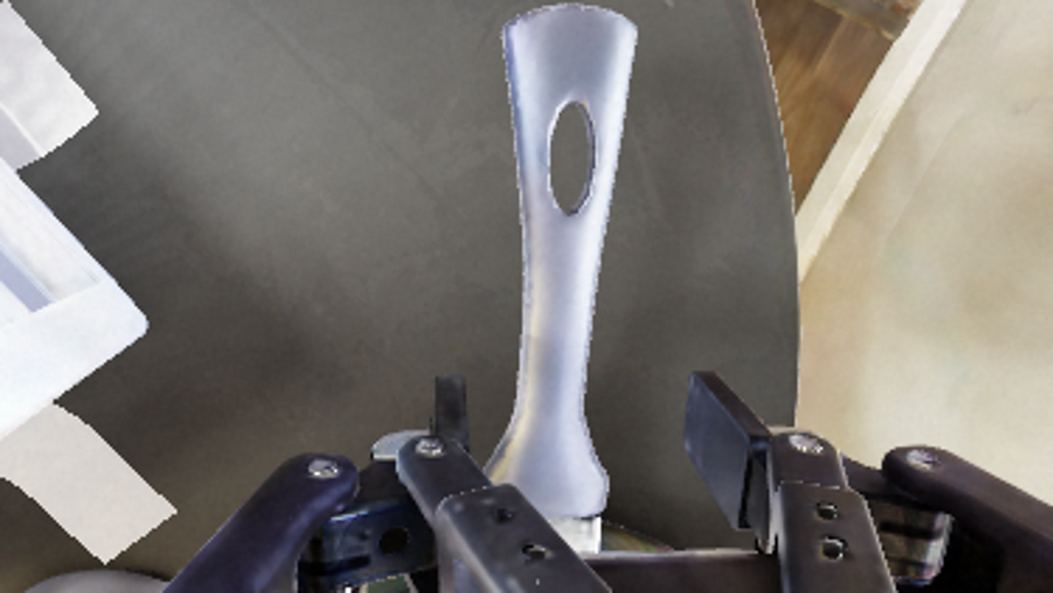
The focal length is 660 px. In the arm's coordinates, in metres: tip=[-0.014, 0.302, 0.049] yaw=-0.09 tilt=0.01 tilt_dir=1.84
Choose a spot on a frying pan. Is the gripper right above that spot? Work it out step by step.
Frying pan: at (599, 66)
Spot straight below the gripper: (557, 357)
Gap right in the picture ≈ 0.005 m
Gap up in the picture ≈ 0.081 m
Picture right, in the arm's axes = (cos(yaw), sin(yaw)) = (cos(-0.09), sin(-0.09)) = (0.996, -0.090)
Picture up, in the arm's axes = (-sin(yaw), cos(yaw)) = (0.090, 0.996)
Move = gap right · picture right + gap up · picture up = 0.005 · (0.996, -0.090) + 0.081 · (0.090, 0.996) = (0.012, 0.080) m
New position = tip + move = (-0.014, 0.302) + (0.012, 0.080) = (-0.002, 0.382) m
Distance to move = √(0.012² + 0.080²) = 0.081 m
Lined up (within 0.02 m)? 0.081 ≥ 0.02, so no
